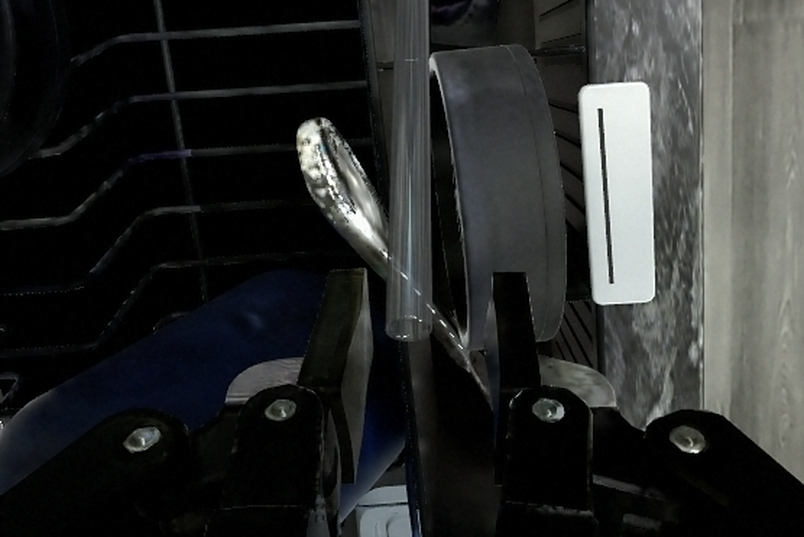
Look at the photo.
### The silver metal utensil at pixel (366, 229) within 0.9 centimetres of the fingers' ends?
no

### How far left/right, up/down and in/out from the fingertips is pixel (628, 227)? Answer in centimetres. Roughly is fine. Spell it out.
five centimetres to the right, one centimetre up and three centimetres forward

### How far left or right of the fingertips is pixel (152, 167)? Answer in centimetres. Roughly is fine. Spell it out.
fourteen centimetres to the left

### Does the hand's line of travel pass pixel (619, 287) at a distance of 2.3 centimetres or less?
no

